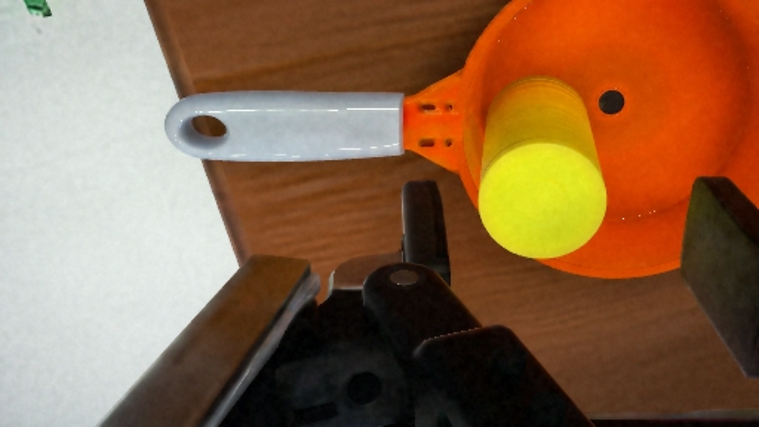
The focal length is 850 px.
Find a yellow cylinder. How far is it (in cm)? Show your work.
Position in the image: (532, 189)
Edge pixels: (482, 166), (600, 166)
Size in pixels = 600 − 482 = 118 px
Physical size ≈ 2.7 cm
Depth = focal length × physical size ÷ size in pixels = 850 × 2.7 ÷ 118 = 19.4 cm
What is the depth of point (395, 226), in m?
0.27
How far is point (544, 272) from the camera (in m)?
0.28
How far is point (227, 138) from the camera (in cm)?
22.6
